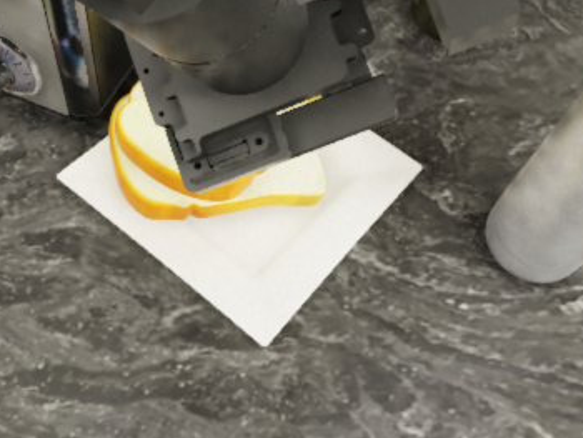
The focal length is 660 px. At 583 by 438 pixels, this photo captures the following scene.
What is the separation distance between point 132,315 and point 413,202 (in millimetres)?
217

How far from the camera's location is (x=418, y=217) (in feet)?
1.578

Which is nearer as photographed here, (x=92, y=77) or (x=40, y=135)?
(x=92, y=77)

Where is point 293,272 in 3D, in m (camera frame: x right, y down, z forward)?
(0.002, 0.035, 0.427)

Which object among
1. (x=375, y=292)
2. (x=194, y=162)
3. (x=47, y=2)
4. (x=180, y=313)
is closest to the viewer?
(x=194, y=162)

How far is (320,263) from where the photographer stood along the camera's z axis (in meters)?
0.430

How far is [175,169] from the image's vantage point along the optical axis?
413mm

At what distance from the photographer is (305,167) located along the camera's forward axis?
0.457m

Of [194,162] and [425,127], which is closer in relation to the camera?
[194,162]

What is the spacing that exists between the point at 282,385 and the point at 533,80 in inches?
13.84

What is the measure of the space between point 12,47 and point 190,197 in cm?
14.7

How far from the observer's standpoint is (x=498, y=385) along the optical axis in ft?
1.386

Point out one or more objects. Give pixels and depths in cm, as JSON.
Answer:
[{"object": "white square plate", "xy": [363, 174], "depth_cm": 47.9}]

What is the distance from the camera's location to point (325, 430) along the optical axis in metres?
0.392

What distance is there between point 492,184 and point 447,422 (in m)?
0.191

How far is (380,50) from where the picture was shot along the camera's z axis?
0.564 m

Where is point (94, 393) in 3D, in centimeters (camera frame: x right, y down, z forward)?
(-11.6, 10.2, 38.4)

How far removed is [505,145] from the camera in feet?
1.734
